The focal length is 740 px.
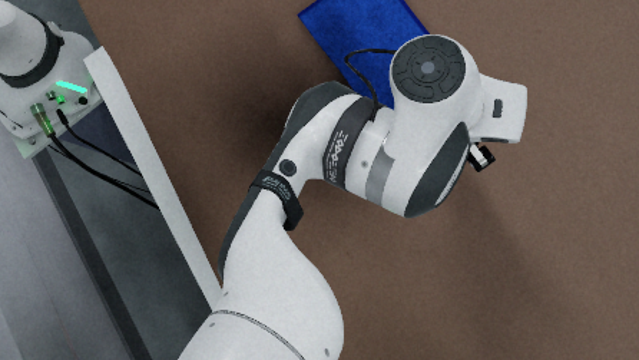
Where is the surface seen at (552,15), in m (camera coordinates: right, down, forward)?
(0.341, -0.241, 1.085)

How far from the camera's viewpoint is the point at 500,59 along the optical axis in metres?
1.094

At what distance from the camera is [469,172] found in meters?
1.084

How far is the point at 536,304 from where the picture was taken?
3.408ft

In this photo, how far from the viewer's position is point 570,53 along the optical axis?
1071 mm

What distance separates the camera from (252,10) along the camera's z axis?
3.931 feet

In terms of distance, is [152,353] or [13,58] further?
[152,353]

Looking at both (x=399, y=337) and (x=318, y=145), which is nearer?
(x=318, y=145)

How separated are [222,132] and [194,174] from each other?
0.081 meters

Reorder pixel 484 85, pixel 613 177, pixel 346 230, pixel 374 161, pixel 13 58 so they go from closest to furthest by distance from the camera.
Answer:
1. pixel 374 161
2. pixel 484 85
3. pixel 613 177
4. pixel 346 230
5. pixel 13 58

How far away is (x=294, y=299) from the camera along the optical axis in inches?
23.31

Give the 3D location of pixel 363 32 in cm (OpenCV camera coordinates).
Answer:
(6.7, -22.8, 114.3)

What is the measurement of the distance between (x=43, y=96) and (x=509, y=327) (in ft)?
2.888

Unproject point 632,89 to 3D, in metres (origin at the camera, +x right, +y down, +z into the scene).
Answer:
(0.440, -0.127, 1.045)

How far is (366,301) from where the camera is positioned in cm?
109.5

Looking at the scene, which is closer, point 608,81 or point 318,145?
point 318,145

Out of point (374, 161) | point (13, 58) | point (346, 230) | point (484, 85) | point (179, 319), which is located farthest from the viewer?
point (179, 319)

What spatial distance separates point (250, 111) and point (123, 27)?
27.6cm

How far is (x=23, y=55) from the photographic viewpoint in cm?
120.1

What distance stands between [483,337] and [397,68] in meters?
0.504

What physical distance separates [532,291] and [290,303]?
558 millimetres

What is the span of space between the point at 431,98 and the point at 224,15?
2.025 feet

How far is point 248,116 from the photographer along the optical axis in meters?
1.176
